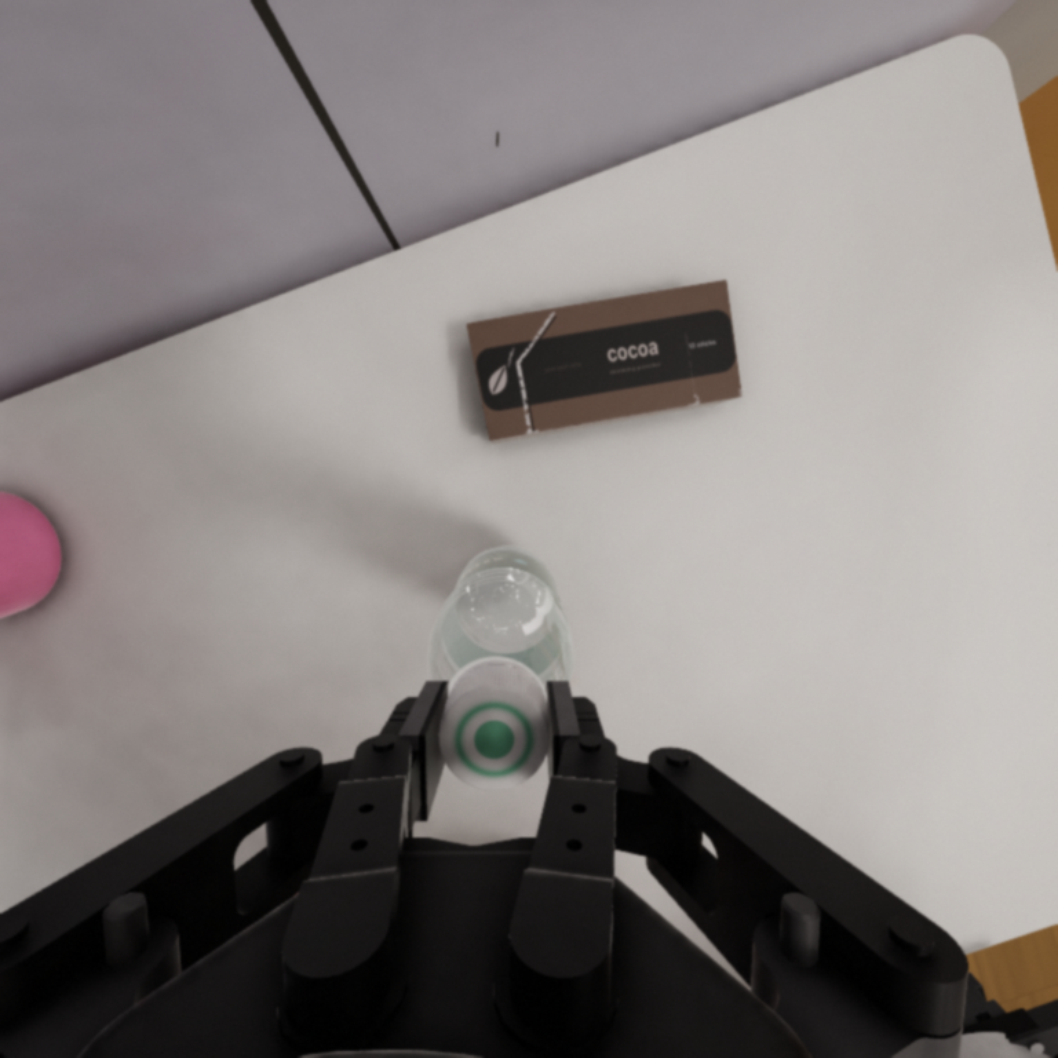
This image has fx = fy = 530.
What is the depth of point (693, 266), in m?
0.333
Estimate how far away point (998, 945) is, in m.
1.236
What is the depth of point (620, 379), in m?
0.307
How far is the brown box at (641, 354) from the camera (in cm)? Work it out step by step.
True size ≈ 14.9 cm
Edge pixels: (478, 384), (734, 338)
Size in pixels = √((734 - 478)² + (384 - 338)²) = 260 px
Depth = focal length × true size / size in pixels = 530 × 14.9 / 260 = 30.4 cm
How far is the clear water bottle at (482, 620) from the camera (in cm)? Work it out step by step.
True size ≈ 5.0 cm
Edge pixels: (436, 618), (568, 626)
Size in pixels = √((568 - 436)² + (626 - 618)²) = 132 px
Depth = focal length × true size / size in pixels = 530 × 5.0 / 132 = 20.1 cm
